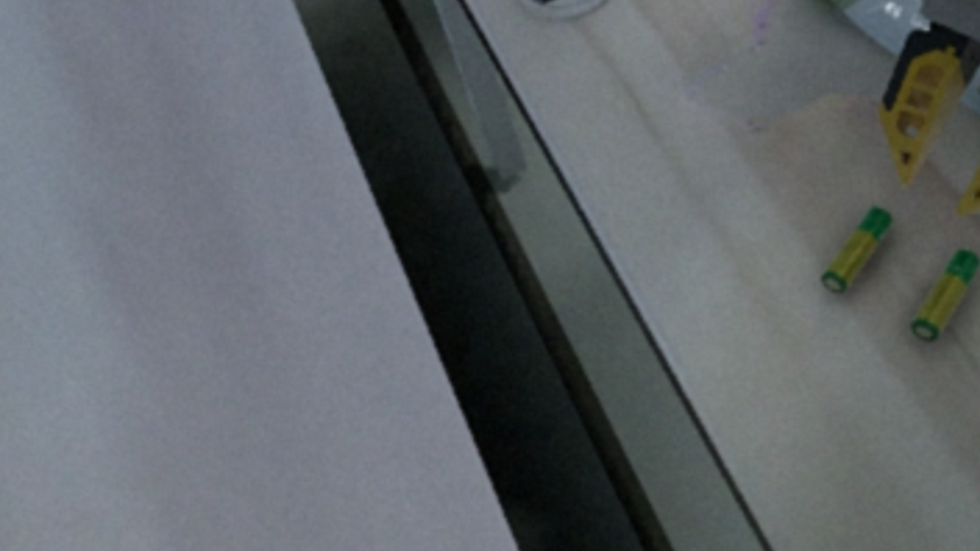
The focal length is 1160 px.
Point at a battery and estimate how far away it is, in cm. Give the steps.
Location: (953, 290)
Opposite edges: (919, 339), (971, 253)
Apparent size = sqrt((971 - 919)^2 + (339 - 253)^2) = 100 px
Physical size: about 5.0 cm
Depth = focal length * physical size / apparent size = 1160 * 5.0 / 100 = 58.0 cm
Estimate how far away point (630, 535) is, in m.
1.298
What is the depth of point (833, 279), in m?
0.559
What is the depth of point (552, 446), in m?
1.375
